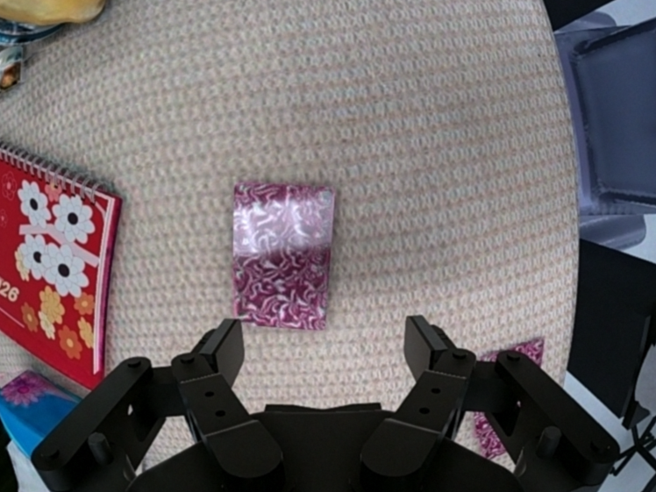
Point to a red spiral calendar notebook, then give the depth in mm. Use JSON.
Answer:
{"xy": [67, 320], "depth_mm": 188}

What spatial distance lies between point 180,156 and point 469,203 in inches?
6.97

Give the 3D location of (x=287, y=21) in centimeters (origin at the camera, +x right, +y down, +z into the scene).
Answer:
(-2.4, -13.2, 16.3)

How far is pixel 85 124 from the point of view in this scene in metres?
0.172

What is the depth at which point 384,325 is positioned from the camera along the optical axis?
204mm

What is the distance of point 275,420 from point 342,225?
0.130 meters

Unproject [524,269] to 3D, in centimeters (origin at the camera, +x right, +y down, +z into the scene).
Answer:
(13.3, 1.6, 19.8)

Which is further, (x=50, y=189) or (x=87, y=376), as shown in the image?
(x=87, y=376)

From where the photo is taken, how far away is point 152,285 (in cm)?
19.6

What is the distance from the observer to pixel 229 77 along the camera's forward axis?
170mm

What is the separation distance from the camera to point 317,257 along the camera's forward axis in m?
0.190

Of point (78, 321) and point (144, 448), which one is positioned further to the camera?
point (78, 321)

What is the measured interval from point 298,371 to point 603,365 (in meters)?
0.365

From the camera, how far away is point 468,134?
0.587 ft

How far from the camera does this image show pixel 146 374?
90mm

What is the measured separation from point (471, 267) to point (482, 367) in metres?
0.108

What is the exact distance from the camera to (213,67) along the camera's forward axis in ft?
0.552

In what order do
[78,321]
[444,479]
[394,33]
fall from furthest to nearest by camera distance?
[78,321]
[394,33]
[444,479]
